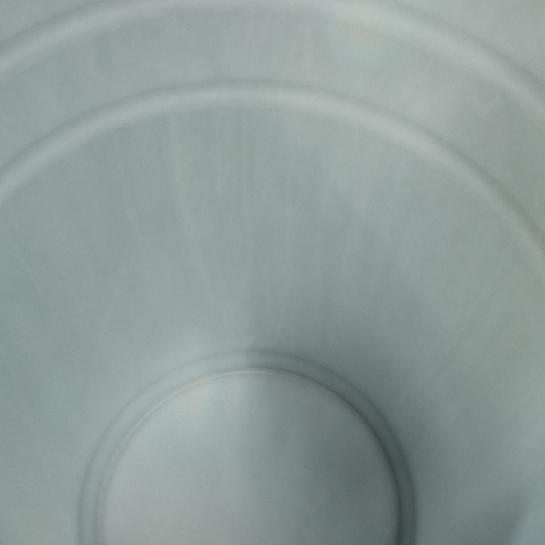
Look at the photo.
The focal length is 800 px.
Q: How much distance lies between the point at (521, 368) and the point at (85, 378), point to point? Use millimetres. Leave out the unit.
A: 76
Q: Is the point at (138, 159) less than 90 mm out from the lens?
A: no
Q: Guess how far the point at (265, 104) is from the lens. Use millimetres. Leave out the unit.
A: 111
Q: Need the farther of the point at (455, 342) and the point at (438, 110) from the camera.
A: point at (455, 342)
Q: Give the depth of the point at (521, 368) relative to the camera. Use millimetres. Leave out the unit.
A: 107
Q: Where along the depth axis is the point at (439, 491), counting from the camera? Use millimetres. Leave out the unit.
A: 140
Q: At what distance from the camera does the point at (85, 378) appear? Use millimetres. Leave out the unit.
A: 143
